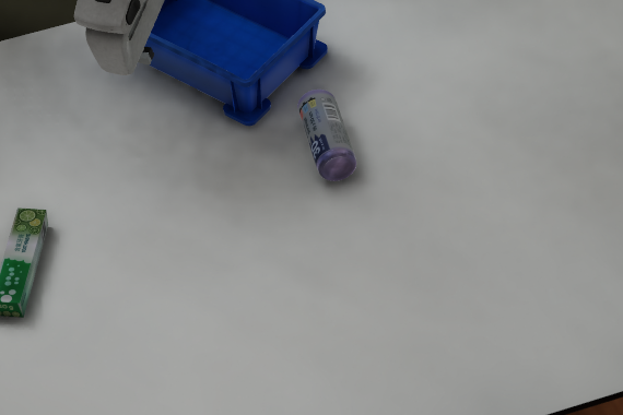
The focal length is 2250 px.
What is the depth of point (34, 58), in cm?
280.4
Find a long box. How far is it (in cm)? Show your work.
Location: (22, 259)
Edge pixels: (3, 258), (36, 266)
Size in the image = √((36 − 3)² + (266 − 258)²) = 34 px
Physical size ≈ 3.9 cm
Distance = focal length × physical size / size in the image = 2250 × 3.9 / 34 = 258.1 cm
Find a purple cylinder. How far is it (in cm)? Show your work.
Location: (321, 106)
Edge pixels: (312, 90), (342, 180)
Size in the image = √((342 − 312)² + (180 − 90)²) = 95 px
Physical size ≈ 11.9 cm
Distance = focal length × physical size / size in the image = 2250 × 11.9 / 95 = 281.8 cm
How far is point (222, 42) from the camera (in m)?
2.808
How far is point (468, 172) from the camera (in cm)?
265.4
